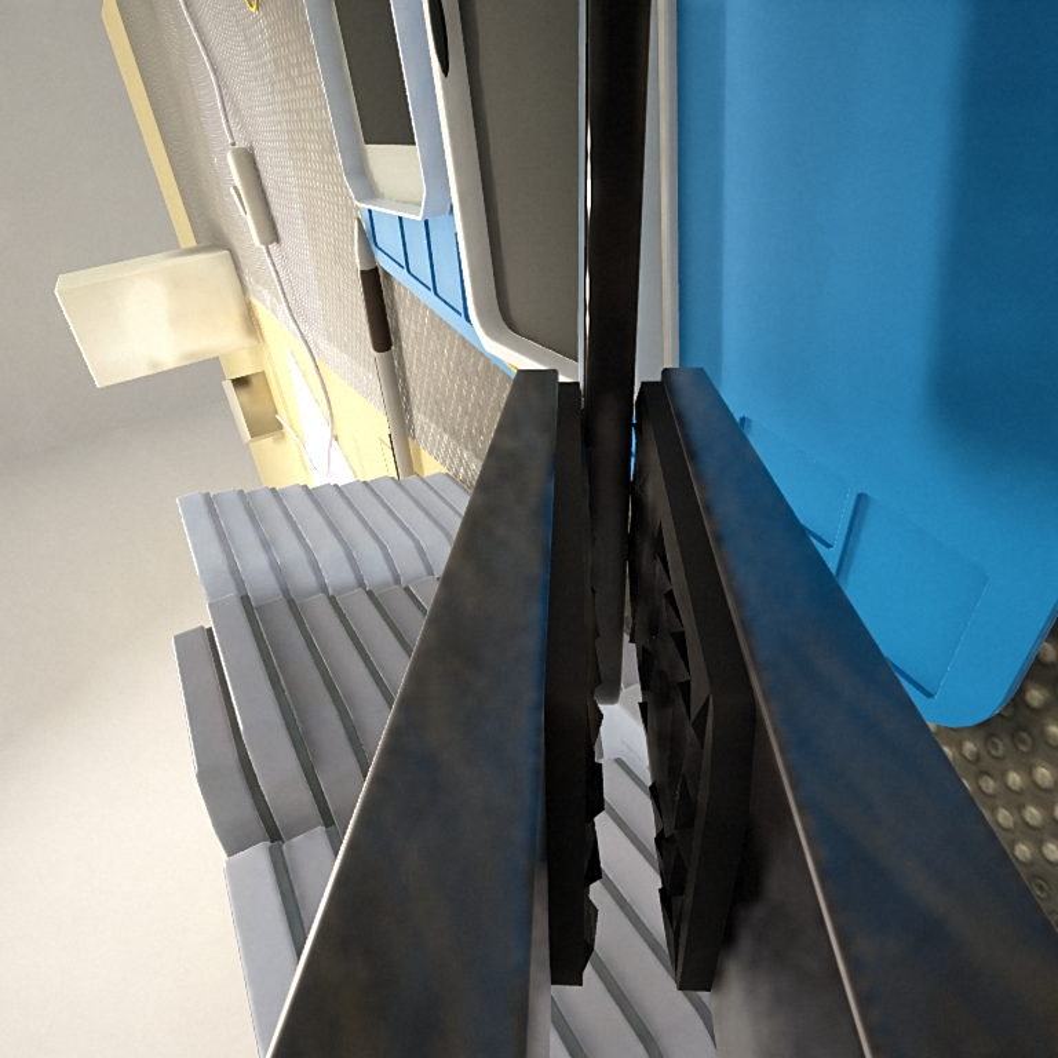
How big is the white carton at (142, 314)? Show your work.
Physical size ~ 16.9 cm
Edge pixels: (73, 333), (241, 288)
Size in the image = sqrt((241 - 73)**2 + (333 - 288)**2) = 174 px
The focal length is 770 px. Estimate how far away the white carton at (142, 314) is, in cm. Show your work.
Distance = focal length * physical size / size in the image = 770 * 16.9 / 174 = 74.8 cm
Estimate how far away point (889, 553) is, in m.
0.136
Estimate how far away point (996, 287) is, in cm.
10.1
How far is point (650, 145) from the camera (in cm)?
14.3
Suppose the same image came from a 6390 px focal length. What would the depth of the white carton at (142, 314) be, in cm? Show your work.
Distance = focal length * physical size / size in the image = 6390 * 16.9 / 174 = 620.6 cm
